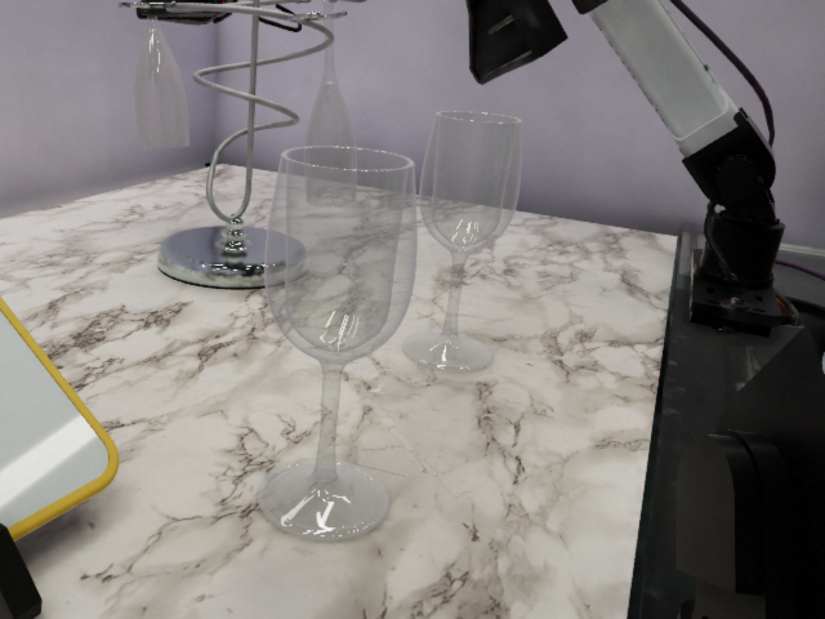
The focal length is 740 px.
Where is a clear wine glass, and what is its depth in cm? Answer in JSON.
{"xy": [159, 115], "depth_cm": 78.2}
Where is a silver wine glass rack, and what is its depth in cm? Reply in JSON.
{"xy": [205, 248], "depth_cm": 72.0}
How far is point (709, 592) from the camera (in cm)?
19.7
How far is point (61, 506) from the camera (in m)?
0.33
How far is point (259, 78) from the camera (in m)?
1.21
